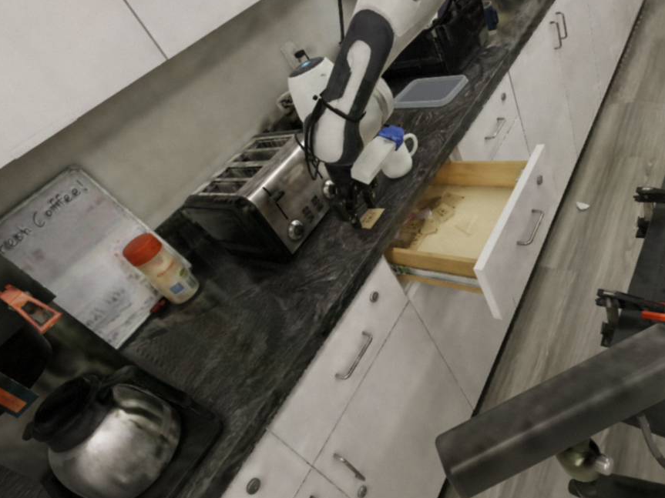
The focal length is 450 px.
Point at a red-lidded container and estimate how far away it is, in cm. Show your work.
Location: (170, 282)
Opposite edges: (132, 239), (190, 297)
Size in pixels = sqrt((190 - 132)**2 + (297 - 239)**2) = 82 px
Physical size ~ 18.4 cm
Depth = focal length * physical size / size in pixels = 450 * 18.4 / 82 = 101.0 cm
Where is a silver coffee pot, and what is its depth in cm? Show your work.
Location: (120, 466)
Opposite edges: (87, 395), (158, 475)
Size in pixels = sqrt((158 - 87)**2 + (475 - 395)**2) = 107 px
Physical size ~ 16.5 cm
Depth = focal length * physical size / size in pixels = 450 * 16.5 / 107 = 69.4 cm
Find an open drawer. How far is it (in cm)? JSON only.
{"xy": [502, 228], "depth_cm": 90.0}
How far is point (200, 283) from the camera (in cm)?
108.9
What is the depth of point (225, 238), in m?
1.06
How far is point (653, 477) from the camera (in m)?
1.18
